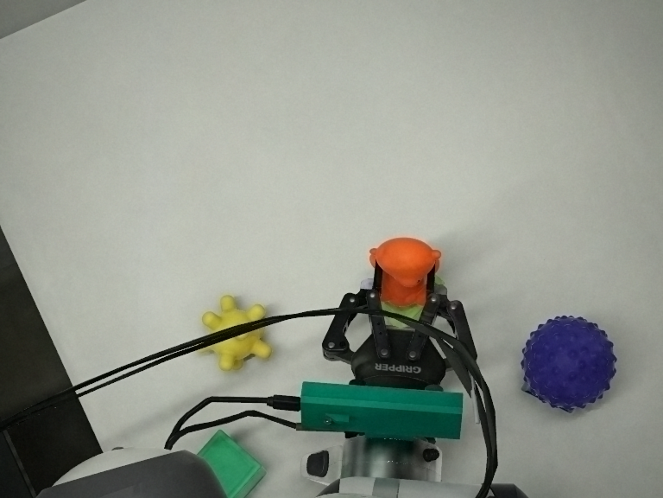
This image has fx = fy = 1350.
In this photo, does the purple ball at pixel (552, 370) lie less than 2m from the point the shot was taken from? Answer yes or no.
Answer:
Yes.
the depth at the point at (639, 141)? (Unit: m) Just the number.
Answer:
1.40
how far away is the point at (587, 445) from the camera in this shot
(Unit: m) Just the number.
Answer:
1.30
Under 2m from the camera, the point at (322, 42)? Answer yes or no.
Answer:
Yes.
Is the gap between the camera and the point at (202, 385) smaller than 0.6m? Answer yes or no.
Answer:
No.
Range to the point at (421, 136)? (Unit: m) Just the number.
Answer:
1.40
